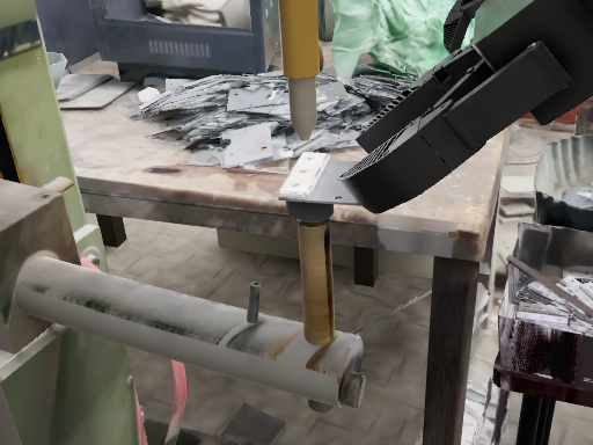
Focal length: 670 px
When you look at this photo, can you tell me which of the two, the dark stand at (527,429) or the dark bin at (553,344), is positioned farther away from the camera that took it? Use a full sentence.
Of the dark stand at (527,429) and the dark bin at (553,344), the one farther from the camera is the dark stand.
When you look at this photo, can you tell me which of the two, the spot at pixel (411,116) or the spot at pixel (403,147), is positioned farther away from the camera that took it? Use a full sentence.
Of the spot at pixel (411,116) and the spot at pixel (403,147), the one farther from the camera is the spot at pixel (411,116).
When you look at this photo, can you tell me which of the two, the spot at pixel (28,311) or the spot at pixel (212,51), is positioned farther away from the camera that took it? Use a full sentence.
Of the spot at pixel (28,311) and the spot at pixel (212,51), the one farther from the camera is the spot at pixel (212,51).
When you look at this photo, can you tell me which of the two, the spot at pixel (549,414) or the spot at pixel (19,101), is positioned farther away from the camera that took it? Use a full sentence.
Of the spot at pixel (549,414) and the spot at pixel (19,101), the one farther from the camera is the spot at pixel (549,414).
